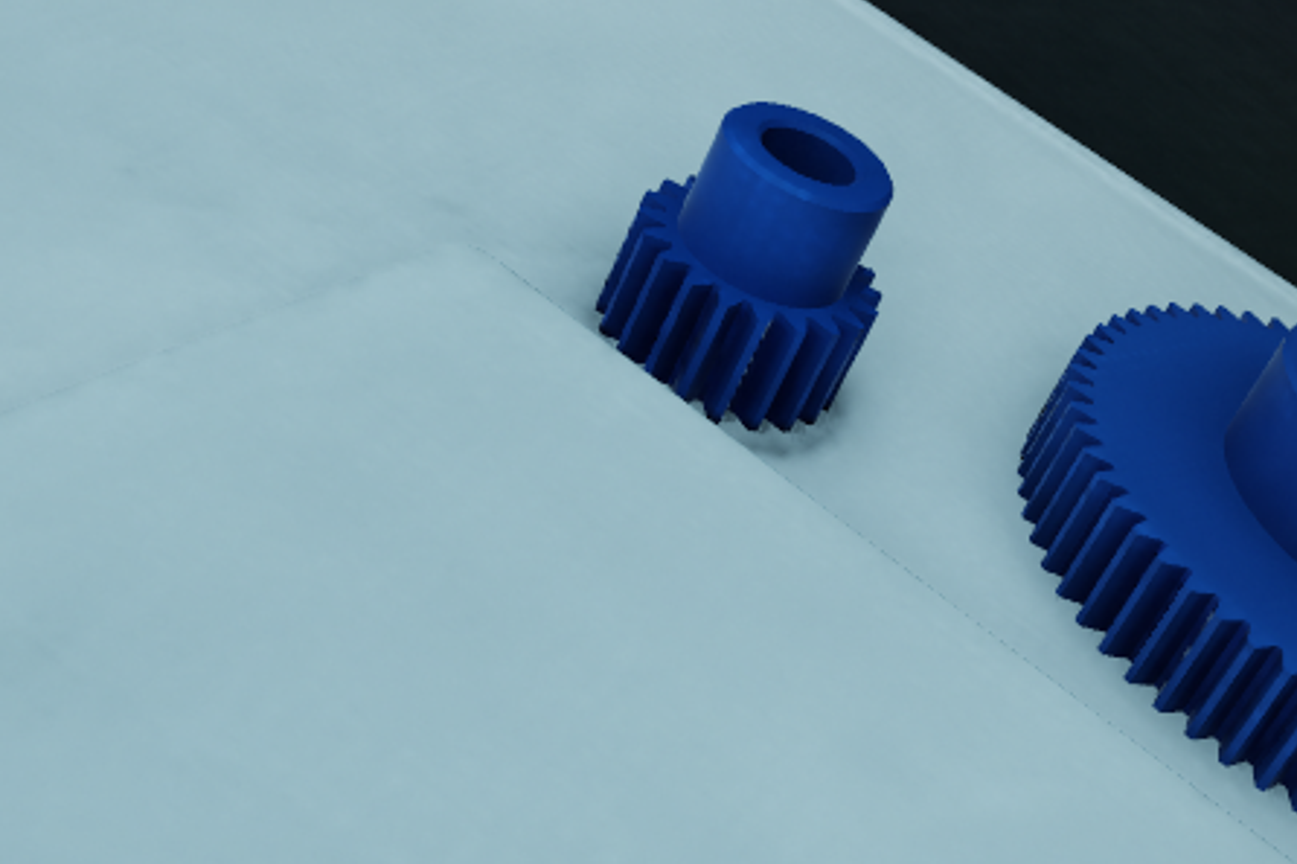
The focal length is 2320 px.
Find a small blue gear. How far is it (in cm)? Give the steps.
Pixel: (754, 341)
Edge pixels: (640, 205), (873, 322)
Apparent span = sqrt((873 - 640)**2 + (322 - 205)**2) = 261 px
Physical span ~ 2.2 cm
Depth = focal length * physical span / apparent span = 2320 * 2.2 / 261 = 19.6 cm
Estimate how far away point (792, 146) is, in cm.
19.2
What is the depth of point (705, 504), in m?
0.155
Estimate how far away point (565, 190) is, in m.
0.211
